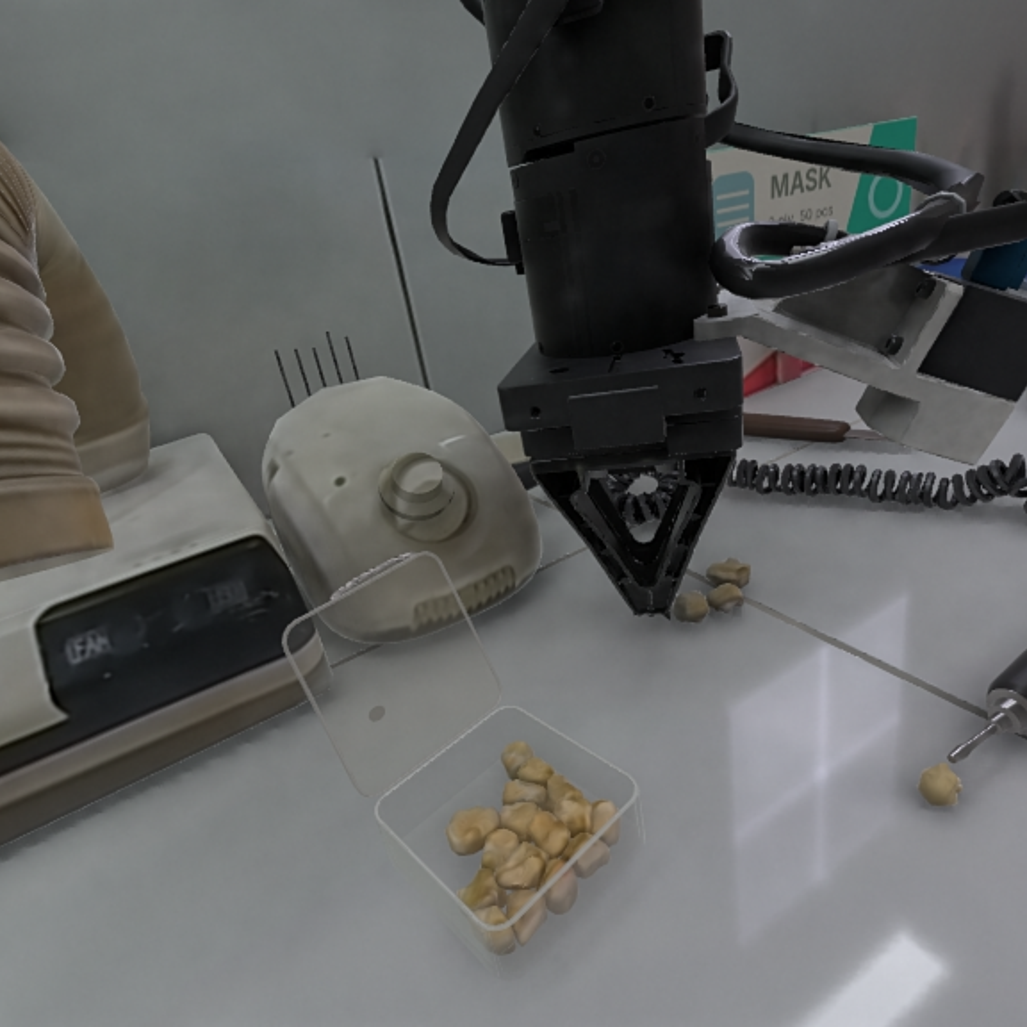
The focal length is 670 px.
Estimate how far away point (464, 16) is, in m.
0.415
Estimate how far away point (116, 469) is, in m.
0.320
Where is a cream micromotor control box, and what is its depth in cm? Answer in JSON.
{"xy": [389, 491], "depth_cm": 27.0}
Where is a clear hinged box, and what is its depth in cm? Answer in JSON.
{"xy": [427, 669], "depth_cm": 19.6}
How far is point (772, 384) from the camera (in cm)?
48.4
